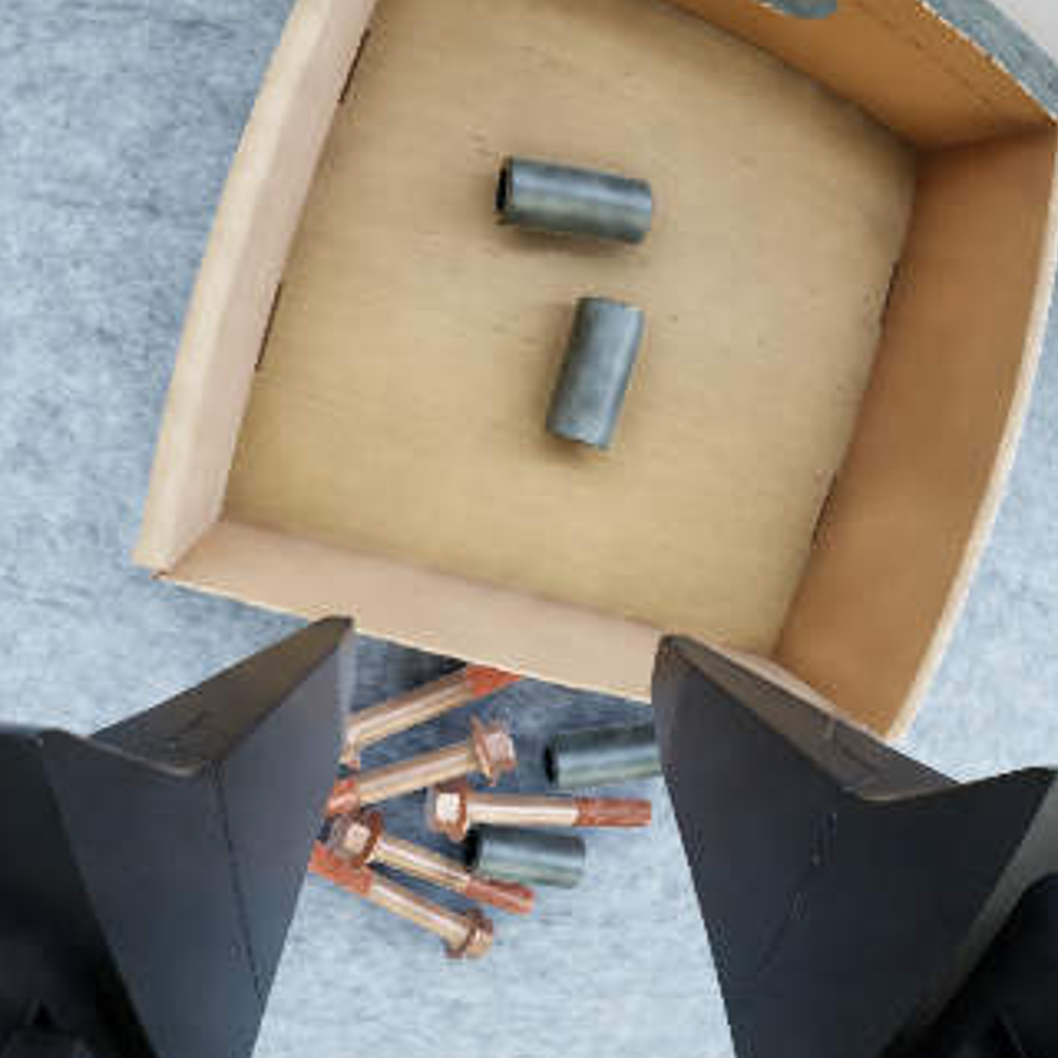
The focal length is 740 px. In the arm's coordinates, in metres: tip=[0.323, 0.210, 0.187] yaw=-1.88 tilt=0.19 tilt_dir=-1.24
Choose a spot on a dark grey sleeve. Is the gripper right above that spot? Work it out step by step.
Dark grey sleeve: at (590, 772)
Where the gripper would land: (436, 532)
Offset right in the image: about 0.045 m
Offset up in the image: about -0.065 m
Image right, in the arm's axes = (cos(yaw), sin(yaw)) = (cos(-1.88), sin(-1.88)) = (-0.304, -0.953)
Image up, in the arm's axes = (-sin(yaw), cos(yaw)) = (0.953, -0.304)
Move = offset right * image right + offset up * image up = 0.045 * (-0.304, -0.953) + (-0.065) * (0.953, -0.304) = (-0.076, -0.023) m
New position = tip + move = (0.323, 0.210) + (-0.076, -0.023) = (0.247, 0.187) m
Distance to move = sqrt((-0.076)^2 + (-0.023)^2) = 0.079 m
Lined up (within 0.02 m)? 0.079 >= 0.02, so no
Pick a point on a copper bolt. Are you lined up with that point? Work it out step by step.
Copper bolt: at (481, 755)
Where the gripper would land: (436, 532)
Offset right in the image: about 0.012 m
Offset up in the image: about -0.057 m
Image right, in the arm's axes = (cos(yaw), sin(yaw)) = (cos(-1.88), sin(-1.88)) = (-0.304, -0.953)
Image up, in the arm's axes = (-sin(yaw), cos(yaw)) = (0.953, -0.304)
Move = offset right * image right + offset up * image up = 0.012 * (-0.304, -0.953) + (-0.057) * (0.953, -0.304) = (-0.058, 0.006) m
New position = tip + move = (0.323, 0.210) + (-0.058, 0.006) = (0.265, 0.216) m
Distance to move = sqrt((-0.058)^2 + 0.006^2) = 0.058 m
Lined up (within 0.02 m)? 0.058 >= 0.02, so no
